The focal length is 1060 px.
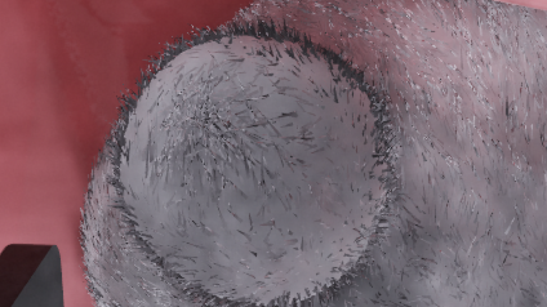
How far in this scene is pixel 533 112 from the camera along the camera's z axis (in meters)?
0.15

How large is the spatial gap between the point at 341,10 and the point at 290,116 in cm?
4.0

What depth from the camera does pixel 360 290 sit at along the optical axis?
0.13m

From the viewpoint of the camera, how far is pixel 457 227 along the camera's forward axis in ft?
0.44

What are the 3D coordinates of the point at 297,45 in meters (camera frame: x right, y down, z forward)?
(0.003, -0.012, 0.123)

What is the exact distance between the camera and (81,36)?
21.0 cm

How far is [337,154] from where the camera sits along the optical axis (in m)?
0.11

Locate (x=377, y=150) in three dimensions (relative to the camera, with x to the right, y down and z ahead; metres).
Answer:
(0.012, 0.000, 0.122)

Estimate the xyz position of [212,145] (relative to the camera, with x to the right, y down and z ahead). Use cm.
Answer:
(-0.6, -0.1, 10.8)

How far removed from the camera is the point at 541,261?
14.3 cm

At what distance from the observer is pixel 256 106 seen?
11.1 cm

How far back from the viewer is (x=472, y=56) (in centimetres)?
14.5

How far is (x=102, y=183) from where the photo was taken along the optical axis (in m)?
0.17
